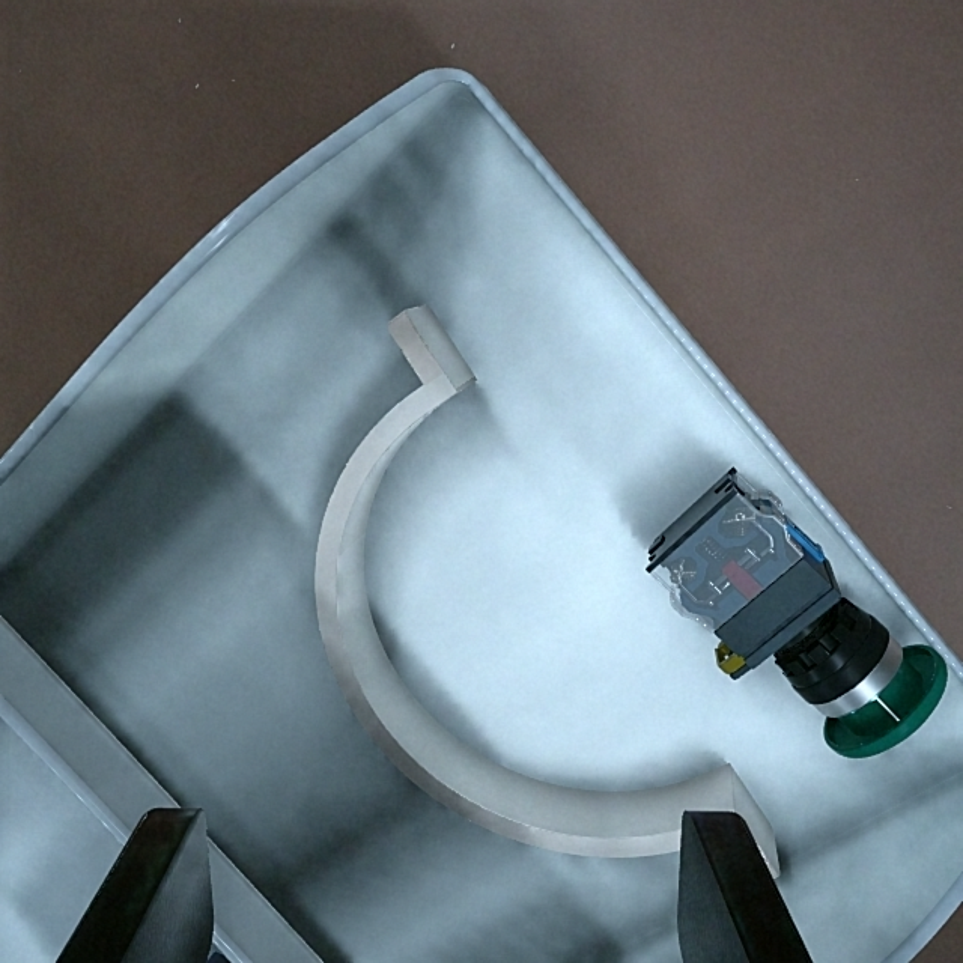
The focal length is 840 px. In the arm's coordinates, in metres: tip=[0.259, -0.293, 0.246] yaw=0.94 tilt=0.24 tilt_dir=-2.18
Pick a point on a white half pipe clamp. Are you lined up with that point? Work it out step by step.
White half pipe clamp: pixel (441, 378)
Going straight down, the gripper lands at: (586, 537)
Gap right in the image ≈ -0.039 m
Gap up in the image ≈ 0.051 m
Image right, in the arm's axes = (cos(yaw), sin(yaw)) = (cos(0.94), sin(0.94)) = (0.590, 0.808)
Image up, in the arm's axes = (-sin(yaw), cos(yaw)) = (-0.808, 0.590)
Move = gap right * image right + gap up * image up = -0.039 * (0.590, 0.808) + 0.051 * (-0.808, 0.590) = (-0.064, -0.001) m
Goal = tip + move = (0.259, -0.293) + (-0.064, -0.001) = (0.195, -0.294) m
Distance to move = sqrt((-0.064)^2 + (-0.001)^2) = 0.064 m
Lined up (within 0.02 m)? 0.064 >= 0.02, so no
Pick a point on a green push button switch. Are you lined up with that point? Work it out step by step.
Green push button switch: pixel (783, 583)
Going straight down, the gripper lands at: (586, 537)
Gap right in the image ≈ 0.054 m
Gap up in the image ≈ 0.000 m
Image right, in the arm's axes = (cos(yaw), sin(yaw)) = (cos(0.94), sin(0.94)) = (0.590, 0.808)
Image up, in the arm's axes = (-sin(yaw), cos(yaw)) = (-0.808, 0.590)
Move = gap right * image right + gap up * image up = 0.054 * (0.590, 0.808) + 0.000 * (-0.808, 0.590) = (0.032, 0.044) m
Goal = tip + move = (0.259, -0.293) + (0.032, 0.044) = (0.291, -0.249) m
Distance to move = sqrt(0.032^2 + 0.044^2) = 0.054 m
Lined up (within 0.02 m)? 0.054 >= 0.02, so no
